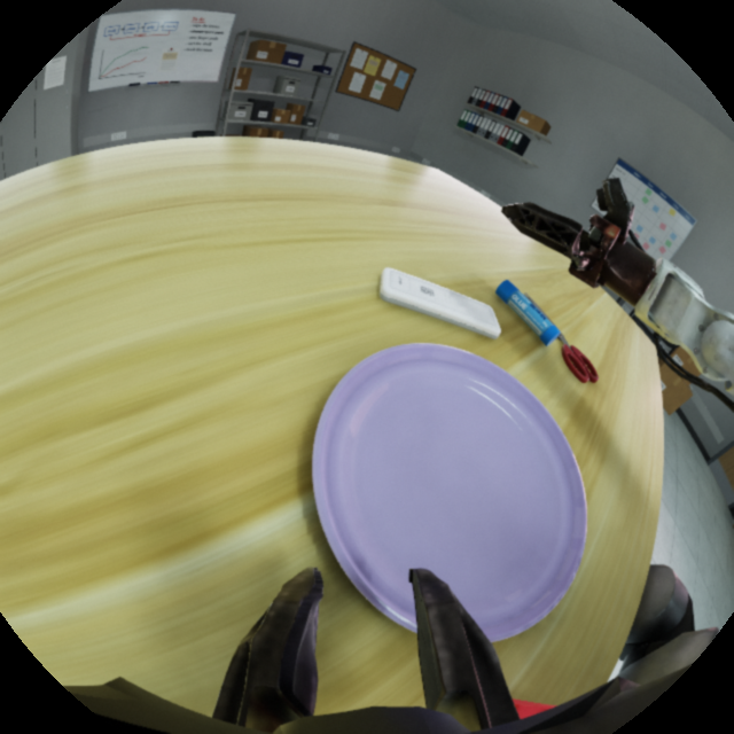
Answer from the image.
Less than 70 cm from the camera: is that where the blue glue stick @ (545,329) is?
Yes.
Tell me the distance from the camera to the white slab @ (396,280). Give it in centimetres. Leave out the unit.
28.0
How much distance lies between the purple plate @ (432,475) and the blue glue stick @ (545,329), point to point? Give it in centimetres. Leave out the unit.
25.8
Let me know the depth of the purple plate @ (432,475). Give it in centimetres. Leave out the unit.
16.8
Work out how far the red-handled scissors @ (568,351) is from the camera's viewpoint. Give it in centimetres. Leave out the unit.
33.2
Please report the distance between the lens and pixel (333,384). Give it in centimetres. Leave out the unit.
19.3
